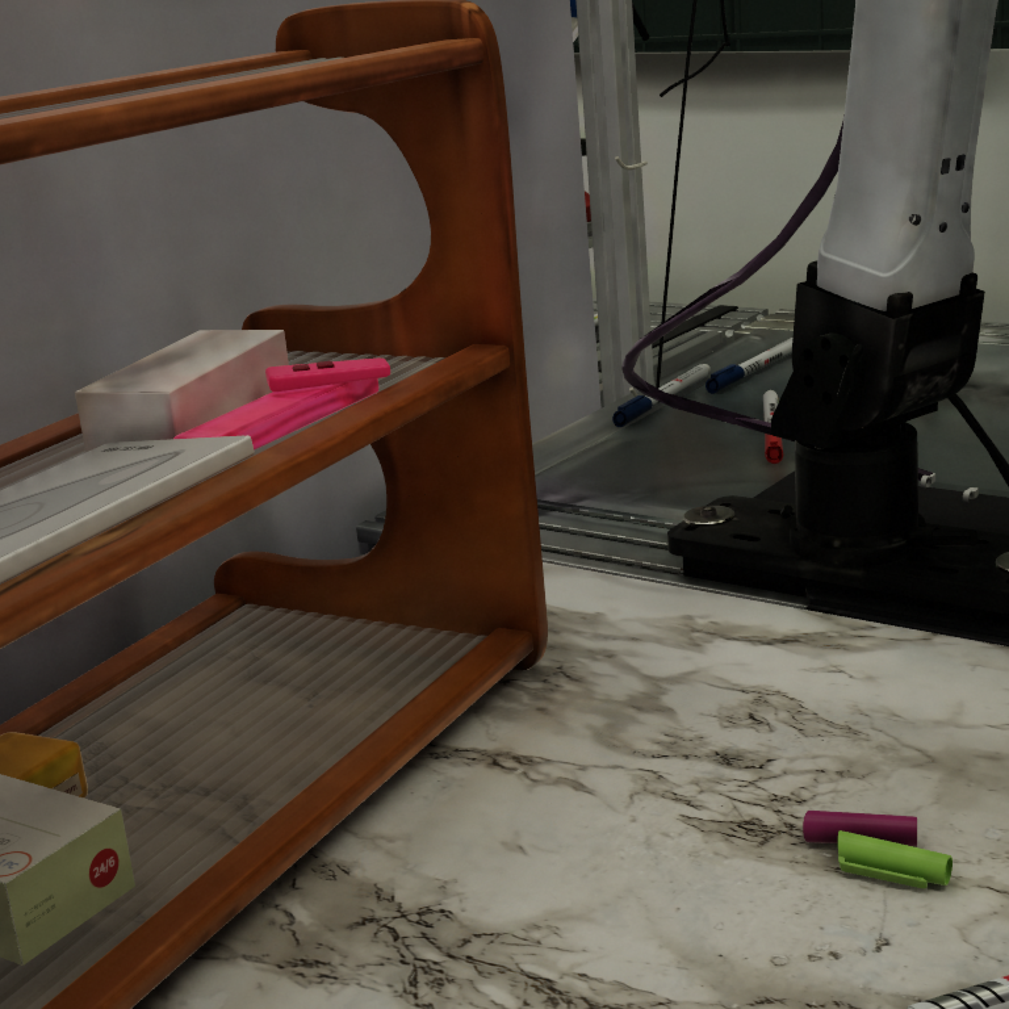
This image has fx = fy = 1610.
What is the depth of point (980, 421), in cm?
108.8
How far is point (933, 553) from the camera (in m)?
0.823
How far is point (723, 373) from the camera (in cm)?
121.3
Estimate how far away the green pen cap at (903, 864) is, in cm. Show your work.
Physical size ≈ 4.1 cm
Edges: (838, 850), (951, 875)
Apparent size = √((951 - 838)² + (875 - 850)²) = 116 px
Depth = focal length × physical size / apparent size = 1610 × 4.1 / 116 = 56.9 cm
